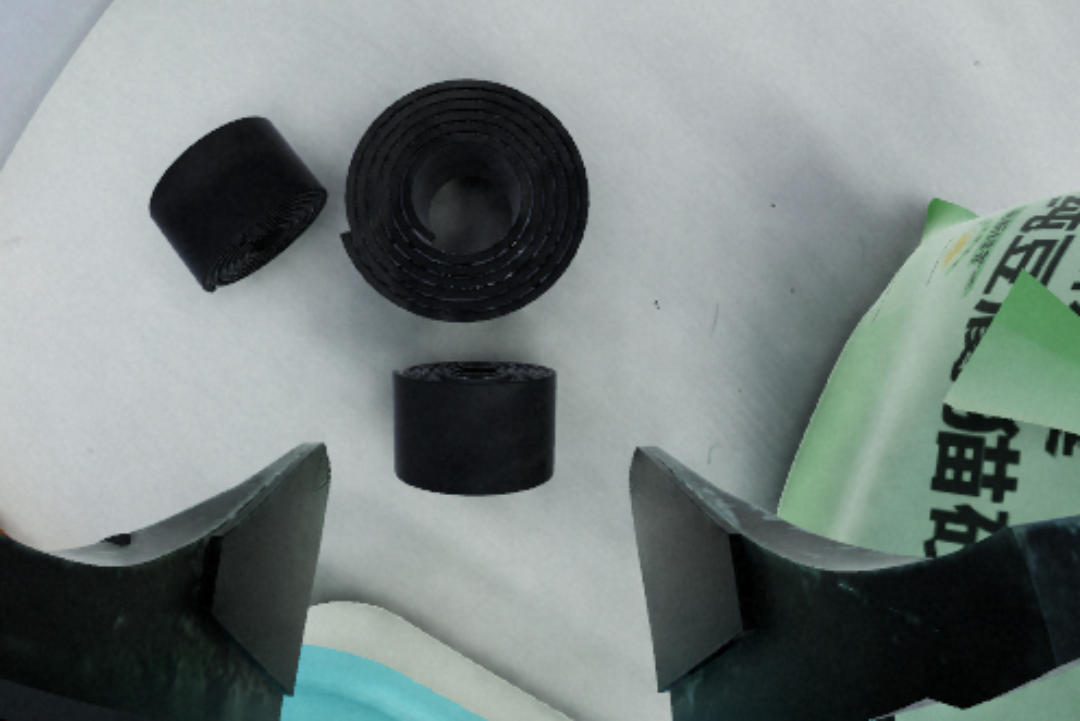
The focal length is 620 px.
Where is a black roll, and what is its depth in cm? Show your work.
Pixel: (499, 436)
Edges: (394, 429), (554, 429)
Span in pixels = 554 - 394 = 160 px
Actual span: about 6.2 cm
Distance = focal length * actual span / span in pixels = 620 * 6.2 / 160 = 24.0 cm
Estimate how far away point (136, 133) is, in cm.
26.1
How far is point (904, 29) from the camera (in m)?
0.243
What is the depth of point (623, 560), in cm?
29.5
